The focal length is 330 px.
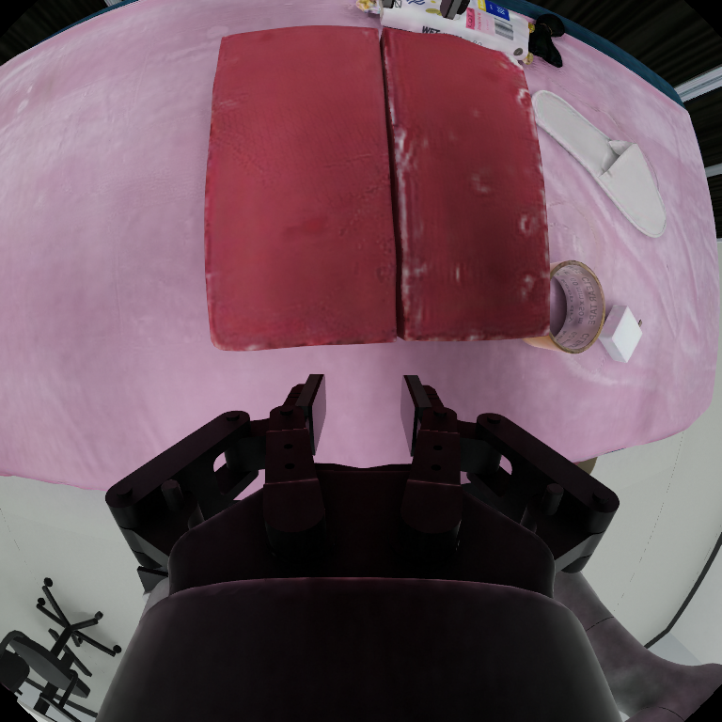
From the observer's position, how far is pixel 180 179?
0.261m

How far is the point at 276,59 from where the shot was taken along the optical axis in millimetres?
156

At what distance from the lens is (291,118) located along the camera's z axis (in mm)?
168

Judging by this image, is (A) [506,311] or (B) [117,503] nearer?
(B) [117,503]

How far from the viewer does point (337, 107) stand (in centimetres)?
17.0

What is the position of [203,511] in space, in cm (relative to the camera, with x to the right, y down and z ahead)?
(-4.8, 4.6, 8.7)

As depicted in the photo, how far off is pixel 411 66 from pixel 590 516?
26.5 centimetres

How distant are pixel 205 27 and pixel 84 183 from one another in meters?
0.239

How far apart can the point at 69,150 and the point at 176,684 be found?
19.04 inches

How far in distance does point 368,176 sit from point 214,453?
0.174 metres

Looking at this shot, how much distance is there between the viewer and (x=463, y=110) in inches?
6.98

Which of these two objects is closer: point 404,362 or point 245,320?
point 245,320

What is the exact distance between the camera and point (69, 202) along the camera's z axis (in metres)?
0.243

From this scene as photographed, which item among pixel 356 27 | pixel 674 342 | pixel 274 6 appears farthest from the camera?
pixel 674 342

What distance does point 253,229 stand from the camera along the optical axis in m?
0.181

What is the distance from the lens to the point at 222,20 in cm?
22.7

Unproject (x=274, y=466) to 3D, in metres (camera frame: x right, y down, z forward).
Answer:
(-0.021, 0.025, 0.076)
